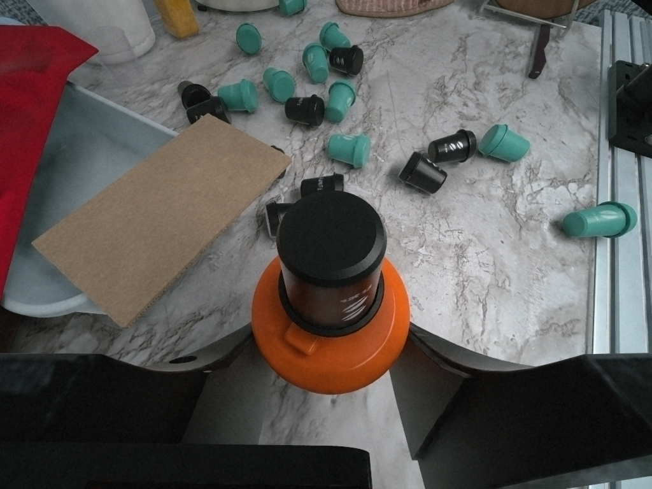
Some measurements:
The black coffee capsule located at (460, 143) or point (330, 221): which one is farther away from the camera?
The black coffee capsule located at (460, 143)
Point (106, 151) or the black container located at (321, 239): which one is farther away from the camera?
Point (106, 151)
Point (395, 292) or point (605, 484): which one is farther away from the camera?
Point (605, 484)
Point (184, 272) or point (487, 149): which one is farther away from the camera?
Point (487, 149)
